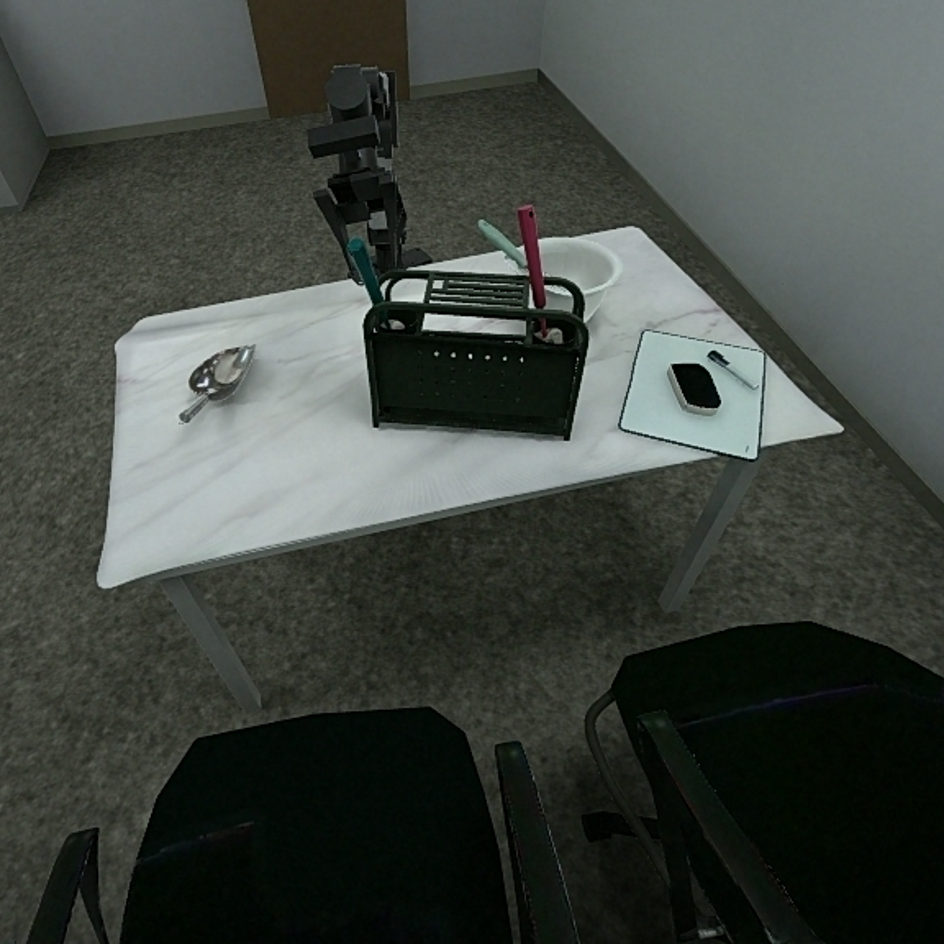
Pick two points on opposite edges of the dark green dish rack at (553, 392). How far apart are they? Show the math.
Real size ≈ 26.5 cm
Opposite edges: (469, 427), (480, 274)
Size in pixels = √((480 - 469)² + (427 - 274)²) = 153 px
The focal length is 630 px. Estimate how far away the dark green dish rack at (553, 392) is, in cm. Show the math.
Distance from the camera = focal length × real size / size in pixels = 630 × 26.5 / 153 = 109.1 cm
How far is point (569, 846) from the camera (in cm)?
131.4
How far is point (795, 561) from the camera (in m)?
1.71
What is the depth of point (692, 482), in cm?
190.3
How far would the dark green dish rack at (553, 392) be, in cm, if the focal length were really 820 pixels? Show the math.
Distance from the camera = focal length × real size / size in pixels = 820 × 26.5 / 153 = 142.0 cm
